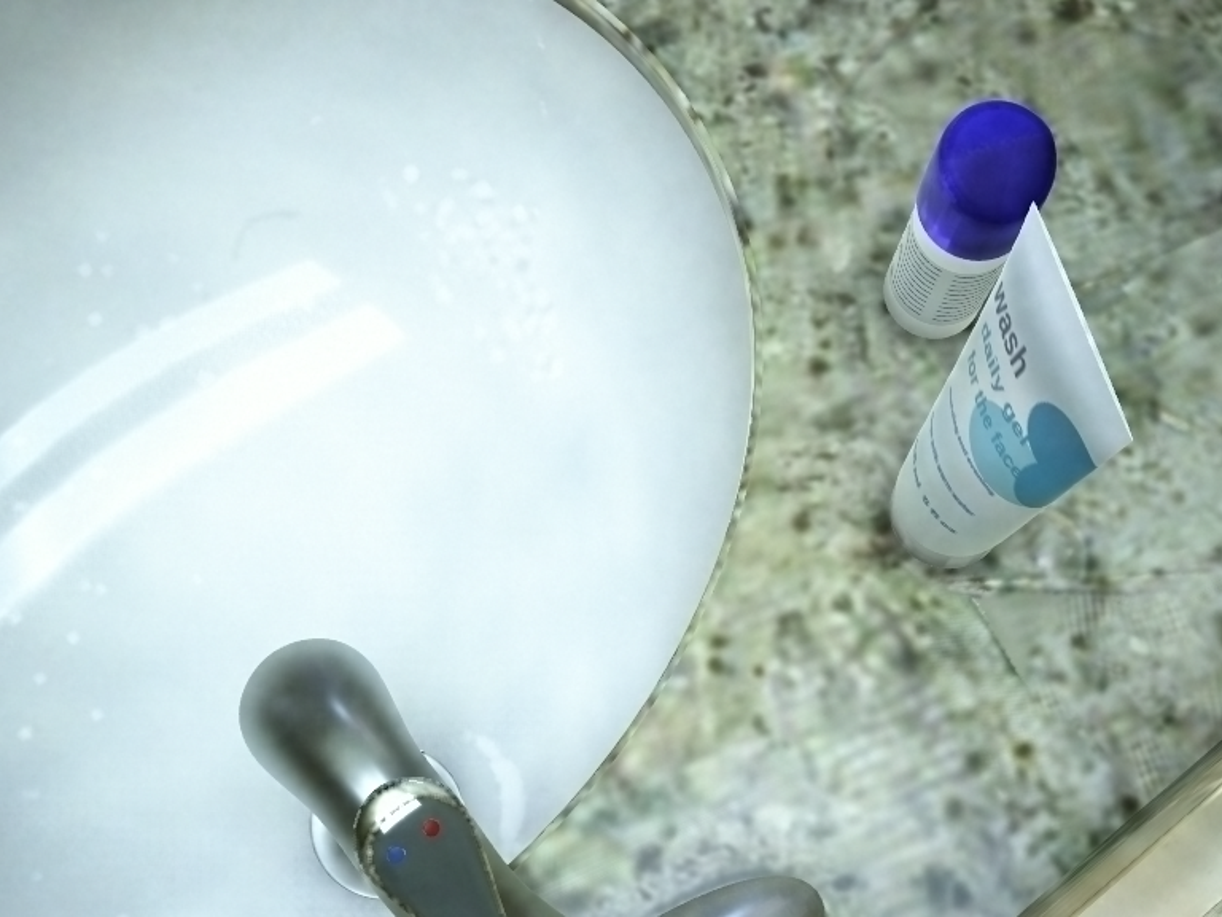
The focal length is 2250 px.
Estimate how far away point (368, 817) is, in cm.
52.0
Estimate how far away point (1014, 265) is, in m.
0.54
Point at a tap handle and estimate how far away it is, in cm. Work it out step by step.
Position in the image: (425, 868)
Endpoints: (366, 875), (480, 837)
Span in pixels = sqrt((480 - 366)^2 + (875 - 837)^2) = 120 px
Real span: about 2.8 cm
Distance = focal length * real span / span in pixels = 2250 * 2.8 / 120 = 52.5 cm
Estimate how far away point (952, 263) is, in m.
0.64
